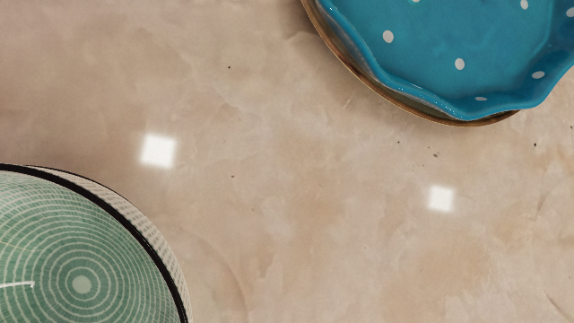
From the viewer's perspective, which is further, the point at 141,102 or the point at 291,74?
the point at 291,74

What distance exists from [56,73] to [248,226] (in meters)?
0.120

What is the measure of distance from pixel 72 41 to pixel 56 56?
0.034 feet

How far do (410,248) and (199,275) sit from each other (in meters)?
0.124

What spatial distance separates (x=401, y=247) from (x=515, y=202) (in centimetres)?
9.0

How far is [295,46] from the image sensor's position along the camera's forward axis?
277mm

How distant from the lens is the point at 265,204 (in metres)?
0.264

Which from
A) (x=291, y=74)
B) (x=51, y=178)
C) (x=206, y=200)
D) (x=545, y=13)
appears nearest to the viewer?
(x=51, y=178)

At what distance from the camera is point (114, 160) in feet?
0.788

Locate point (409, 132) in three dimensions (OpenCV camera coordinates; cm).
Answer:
(7.3, -1.7, 29.8)

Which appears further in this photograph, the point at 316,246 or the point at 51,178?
the point at 316,246

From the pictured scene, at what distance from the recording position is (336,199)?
10.97 inches

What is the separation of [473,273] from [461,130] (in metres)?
0.089

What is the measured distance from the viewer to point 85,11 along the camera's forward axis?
0.790ft

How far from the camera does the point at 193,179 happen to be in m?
0.252

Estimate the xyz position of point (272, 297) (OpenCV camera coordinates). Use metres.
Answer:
(-0.008, 0.072, 0.262)

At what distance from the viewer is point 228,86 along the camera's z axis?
10.32 inches

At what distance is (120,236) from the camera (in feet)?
0.601

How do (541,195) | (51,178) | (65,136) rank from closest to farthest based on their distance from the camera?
(51,178) < (65,136) < (541,195)

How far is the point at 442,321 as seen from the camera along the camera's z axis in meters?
0.296

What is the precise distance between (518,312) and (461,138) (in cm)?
11.7

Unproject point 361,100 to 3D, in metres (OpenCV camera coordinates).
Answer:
(0.043, -0.036, 0.289)

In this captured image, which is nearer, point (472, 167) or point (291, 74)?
point (291, 74)
